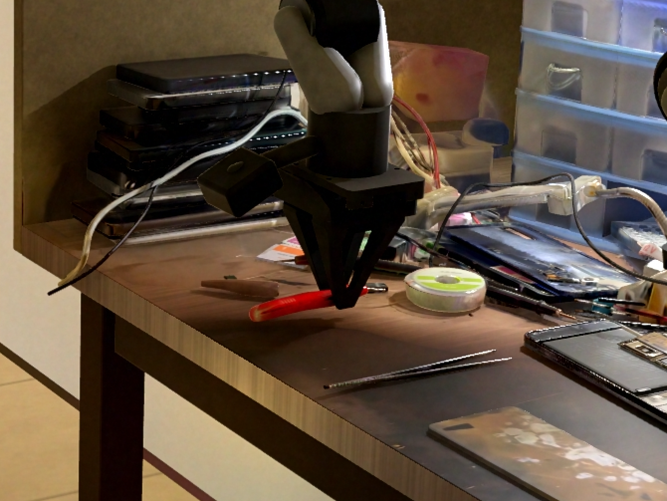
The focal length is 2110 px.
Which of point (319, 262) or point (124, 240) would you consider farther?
point (124, 240)

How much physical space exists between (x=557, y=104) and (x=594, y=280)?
0.192m

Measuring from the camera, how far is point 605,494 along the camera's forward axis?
4.024 ft

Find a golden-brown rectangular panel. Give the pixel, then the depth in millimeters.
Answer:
(553,458), 1272 millimeters

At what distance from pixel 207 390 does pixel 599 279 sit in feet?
0.996

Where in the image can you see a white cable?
[124,196]

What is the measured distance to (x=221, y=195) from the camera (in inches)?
54.71

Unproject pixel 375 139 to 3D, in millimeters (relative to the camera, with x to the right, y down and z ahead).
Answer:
(29, -75, 1430)

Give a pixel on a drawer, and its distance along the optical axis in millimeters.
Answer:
(578,11), 1658 millimeters

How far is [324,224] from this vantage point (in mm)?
1430

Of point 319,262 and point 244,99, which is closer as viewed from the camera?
point 319,262

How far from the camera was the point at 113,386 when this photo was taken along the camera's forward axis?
5.577 feet

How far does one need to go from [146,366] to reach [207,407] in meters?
0.093

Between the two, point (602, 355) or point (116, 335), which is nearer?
point (602, 355)

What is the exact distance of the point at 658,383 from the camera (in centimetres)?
138.5

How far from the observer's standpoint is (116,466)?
67.88 inches

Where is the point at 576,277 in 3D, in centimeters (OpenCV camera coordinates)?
(18.1, 2.0, 157.4)

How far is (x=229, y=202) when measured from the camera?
1.387 meters

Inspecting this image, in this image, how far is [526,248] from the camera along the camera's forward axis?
5.364 ft

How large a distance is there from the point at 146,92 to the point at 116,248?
13.7 centimetres
